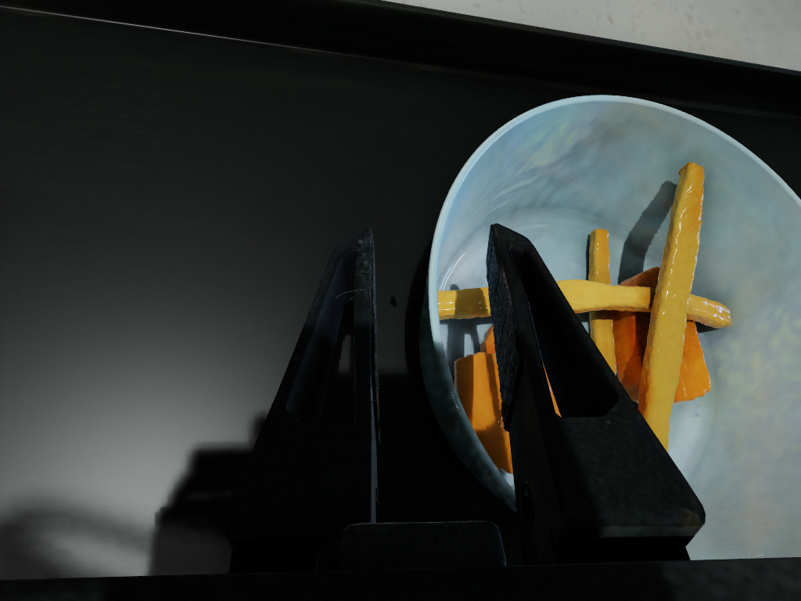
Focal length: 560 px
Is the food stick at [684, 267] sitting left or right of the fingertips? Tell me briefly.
Easy: right.
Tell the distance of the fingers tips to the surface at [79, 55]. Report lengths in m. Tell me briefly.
Roughly 0.125 m.
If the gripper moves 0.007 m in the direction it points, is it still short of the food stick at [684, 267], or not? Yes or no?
Yes
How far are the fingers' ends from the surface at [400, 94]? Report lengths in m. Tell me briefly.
Around 0.089 m to the surface at [400, 94].
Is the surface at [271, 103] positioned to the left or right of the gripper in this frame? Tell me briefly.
Left!
